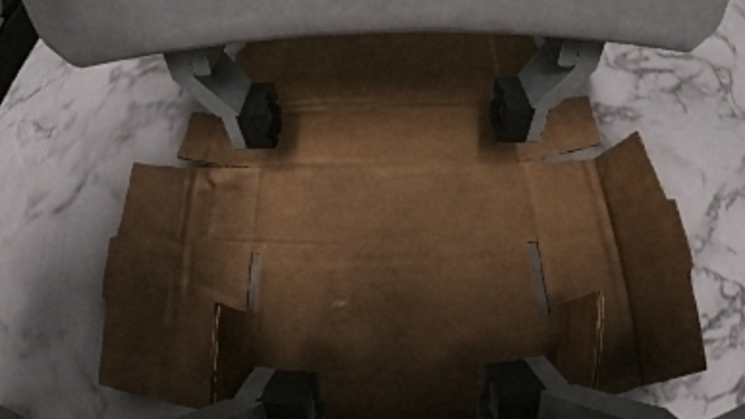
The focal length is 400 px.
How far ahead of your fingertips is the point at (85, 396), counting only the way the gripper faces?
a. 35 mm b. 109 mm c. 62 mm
a. 35 mm
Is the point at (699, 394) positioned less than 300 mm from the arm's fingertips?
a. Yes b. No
a. Yes
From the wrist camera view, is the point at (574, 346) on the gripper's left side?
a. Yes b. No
b. No
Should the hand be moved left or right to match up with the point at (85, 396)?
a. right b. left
b. left
